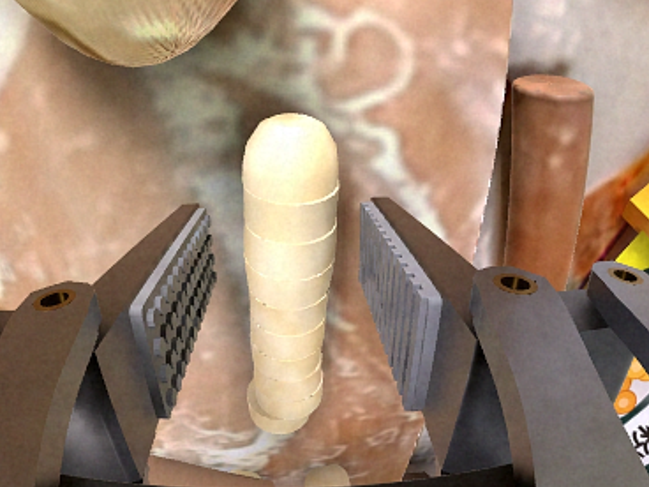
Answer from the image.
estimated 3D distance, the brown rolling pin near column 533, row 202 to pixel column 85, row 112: 0.144 meters
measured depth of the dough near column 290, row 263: 0.107 meters
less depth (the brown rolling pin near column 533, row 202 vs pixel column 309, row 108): pixel column 309, row 108
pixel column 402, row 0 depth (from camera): 0.096 meters
